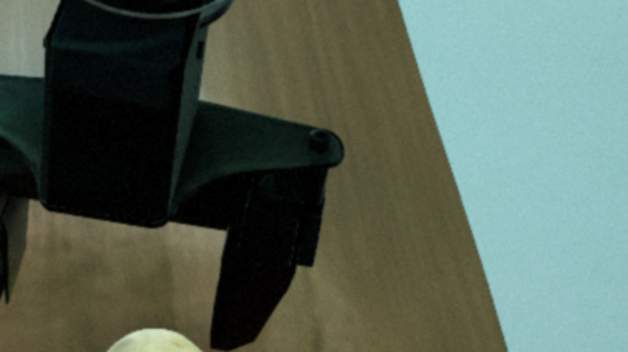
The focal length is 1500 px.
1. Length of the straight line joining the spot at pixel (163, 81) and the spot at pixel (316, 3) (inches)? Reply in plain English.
The 3D distance between the spot at pixel (163, 81) and the spot at pixel (316, 3) comes to 12.2 inches.
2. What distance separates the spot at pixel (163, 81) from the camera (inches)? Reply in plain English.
The spot at pixel (163, 81) appears at a camera distance of 11.8 inches.
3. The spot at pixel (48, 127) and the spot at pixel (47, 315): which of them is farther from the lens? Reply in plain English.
Comparing the spot at pixel (48, 127) with the spot at pixel (47, 315), the object at greater depth is the spot at pixel (47, 315).
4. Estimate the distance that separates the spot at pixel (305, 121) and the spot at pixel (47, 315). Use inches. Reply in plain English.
Measured in 3D, the distance from the spot at pixel (305, 121) to the spot at pixel (47, 315) is 5.2 inches.
